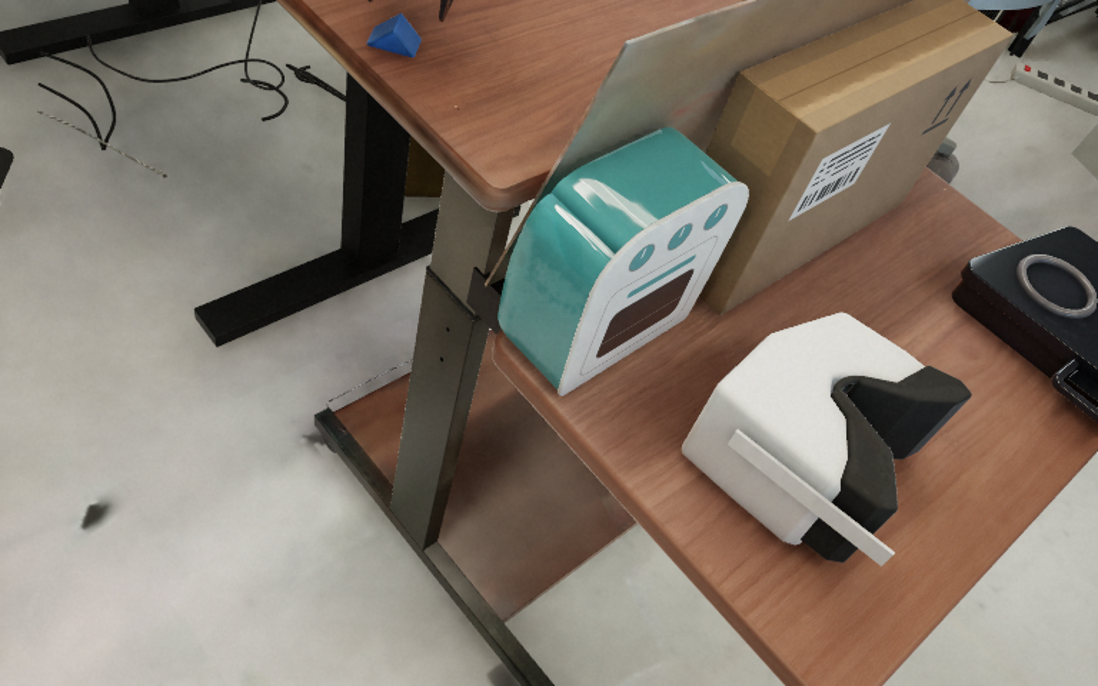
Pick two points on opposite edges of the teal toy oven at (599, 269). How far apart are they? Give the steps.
True size ≈ 21.8 cm
Edge pixels: (515, 345), (718, 164)
Size in the image = √((718 - 515)² + (345 - 164)²) = 272 px
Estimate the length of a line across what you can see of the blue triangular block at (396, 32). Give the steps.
True size ≈ 3.9 cm
Edge pixels: (375, 27), (421, 39)
Size in the image = √((421 - 375)² + (39 - 27)²) = 48 px
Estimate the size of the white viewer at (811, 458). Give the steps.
True size ≈ 18.1 cm
Edge pixels: (770, 530), (882, 337)
Size in the image = √((882 - 770)² + (530 - 337)²) = 223 px
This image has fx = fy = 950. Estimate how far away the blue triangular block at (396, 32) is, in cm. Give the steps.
Distance = focal length × true size / size in the image = 950 × 3.9 / 48 = 77.2 cm
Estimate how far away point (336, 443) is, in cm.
134.6
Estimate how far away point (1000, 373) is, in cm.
90.8
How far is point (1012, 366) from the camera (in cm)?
91.8
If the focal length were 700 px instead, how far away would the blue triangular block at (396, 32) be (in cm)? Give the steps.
Distance = focal length × true size / size in the image = 700 × 3.9 / 48 = 56.9 cm
